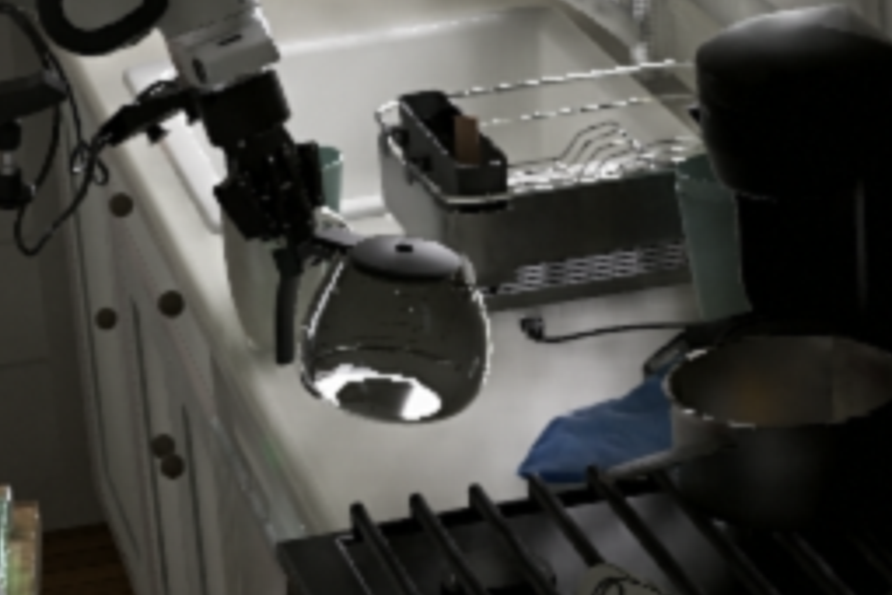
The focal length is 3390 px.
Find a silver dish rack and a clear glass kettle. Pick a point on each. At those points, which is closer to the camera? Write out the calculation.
Silver dish rack: at (557, 211), depth ≈ 317.3 cm
Clear glass kettle: at (390, 295), depth ≈ 279.1 cm
Comparison: 279.1 < 317.3
Closer to the camera: clear glass kettle
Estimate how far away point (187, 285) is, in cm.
341.1
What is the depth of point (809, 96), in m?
2.775
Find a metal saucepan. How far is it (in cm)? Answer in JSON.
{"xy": [820, 404], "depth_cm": 273.1}
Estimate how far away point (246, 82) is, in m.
2.856
